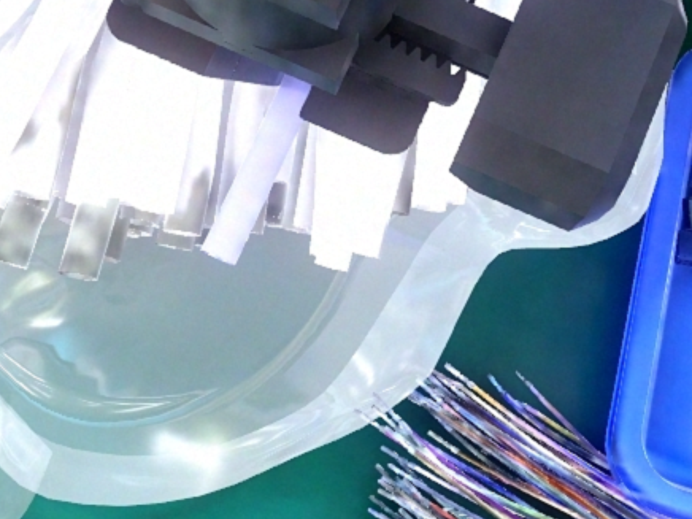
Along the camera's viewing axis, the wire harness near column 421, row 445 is 320 millimetres out.
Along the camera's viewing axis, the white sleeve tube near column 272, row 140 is 339 millimetres out.
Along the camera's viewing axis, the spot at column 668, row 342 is 392 millimetres out.
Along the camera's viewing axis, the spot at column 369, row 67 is 260 millimetres out.
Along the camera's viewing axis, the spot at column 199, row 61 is 279 millimetres out.
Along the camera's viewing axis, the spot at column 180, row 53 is 280 millimetres out.
